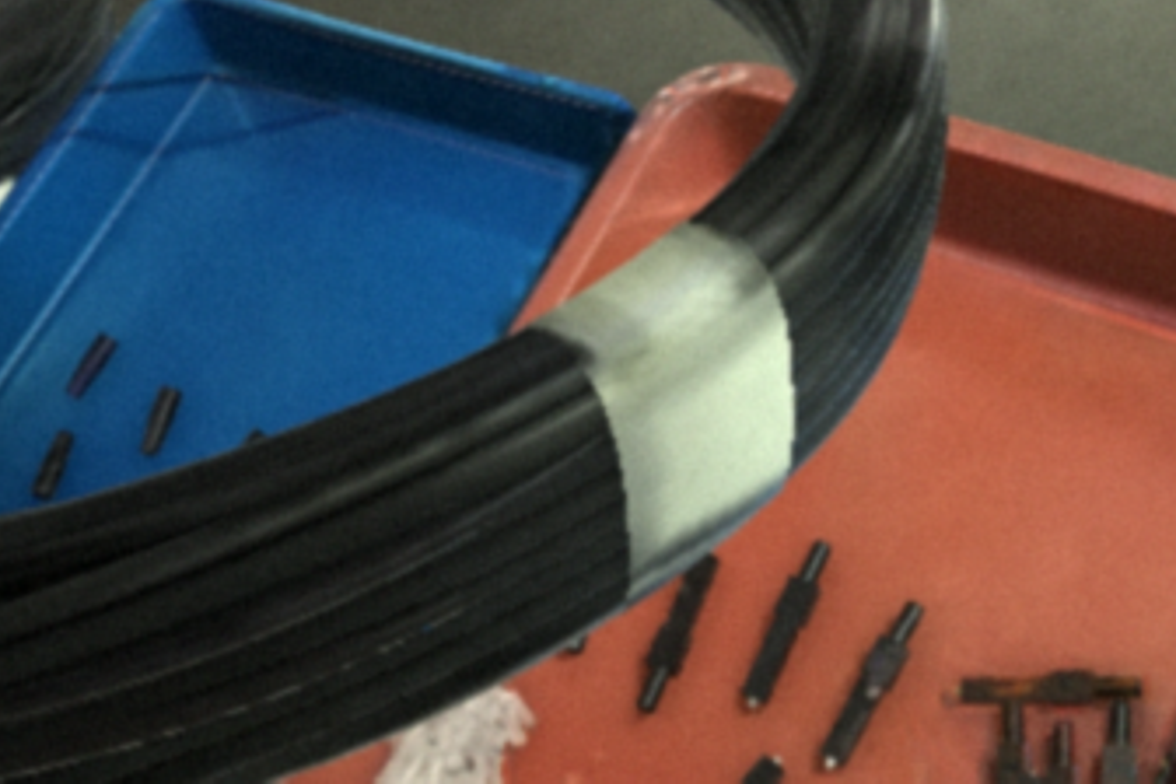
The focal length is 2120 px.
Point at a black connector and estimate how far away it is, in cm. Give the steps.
Pixel: (803, 589)
Opposite edges: (751, 706), (823, 543)
Span in the image = √((823 − 751)² + (706 − 543)²) = 178 px
Real span ≈ 5.5 cm
Distance = focal length × real span ÷ span in the image = 2120 × 5.5 ÷ 178 = 65.5 cm
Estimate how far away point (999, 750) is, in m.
0.621
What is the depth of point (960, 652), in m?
0.648
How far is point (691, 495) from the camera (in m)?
0.261
